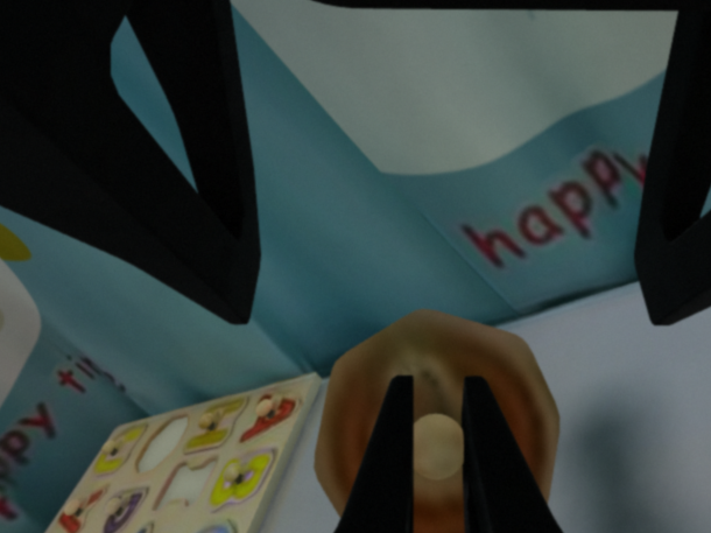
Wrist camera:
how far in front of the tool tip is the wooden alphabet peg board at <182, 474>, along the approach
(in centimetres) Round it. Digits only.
16
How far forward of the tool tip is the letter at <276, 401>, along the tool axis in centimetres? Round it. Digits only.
18
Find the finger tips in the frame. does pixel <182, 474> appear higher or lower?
lower
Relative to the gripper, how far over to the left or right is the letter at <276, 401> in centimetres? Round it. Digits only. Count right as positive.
-8
